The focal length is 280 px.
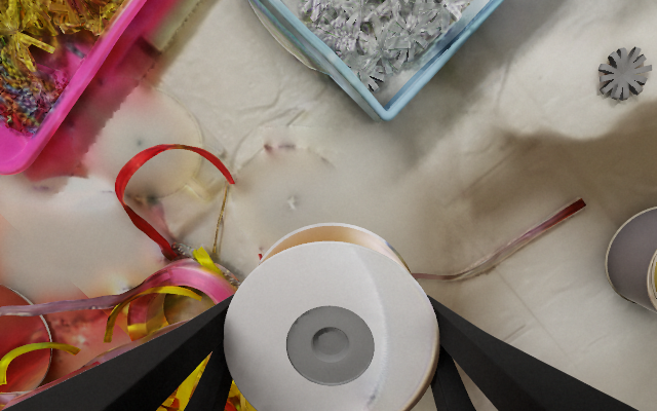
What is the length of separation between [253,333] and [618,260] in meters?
0.227

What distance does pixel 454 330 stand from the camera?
0.259 feet

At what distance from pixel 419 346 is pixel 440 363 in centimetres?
1.2

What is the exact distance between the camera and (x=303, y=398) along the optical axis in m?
0.093

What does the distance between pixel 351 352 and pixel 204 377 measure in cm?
4.8

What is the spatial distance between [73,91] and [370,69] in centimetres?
16.7

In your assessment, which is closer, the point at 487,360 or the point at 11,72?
the point at 487,360

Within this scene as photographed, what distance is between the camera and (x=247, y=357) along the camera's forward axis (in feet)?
0.300

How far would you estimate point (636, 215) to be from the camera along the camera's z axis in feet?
0.599

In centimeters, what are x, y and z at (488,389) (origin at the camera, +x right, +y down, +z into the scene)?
(3.6, 4.1, 6.3)

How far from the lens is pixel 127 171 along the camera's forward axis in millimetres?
141

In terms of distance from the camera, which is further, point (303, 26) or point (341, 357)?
point (303, 26)

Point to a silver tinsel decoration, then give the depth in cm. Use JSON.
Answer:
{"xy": [343, 36], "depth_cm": 15.7}

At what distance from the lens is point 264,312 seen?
8.9 centimetres

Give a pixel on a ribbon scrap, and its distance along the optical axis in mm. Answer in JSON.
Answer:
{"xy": [512, 248], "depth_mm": 187}

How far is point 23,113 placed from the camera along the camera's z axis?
0.585 feet

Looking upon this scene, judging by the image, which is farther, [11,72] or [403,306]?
[11,72]

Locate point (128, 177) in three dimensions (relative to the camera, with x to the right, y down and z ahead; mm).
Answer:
(-100, -14, 142)

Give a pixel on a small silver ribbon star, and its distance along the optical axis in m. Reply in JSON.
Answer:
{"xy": [623, 70], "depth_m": 0.167}

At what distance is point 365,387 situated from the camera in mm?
92

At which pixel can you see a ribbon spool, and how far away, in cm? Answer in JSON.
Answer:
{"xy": [622, 273], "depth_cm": 17.8}
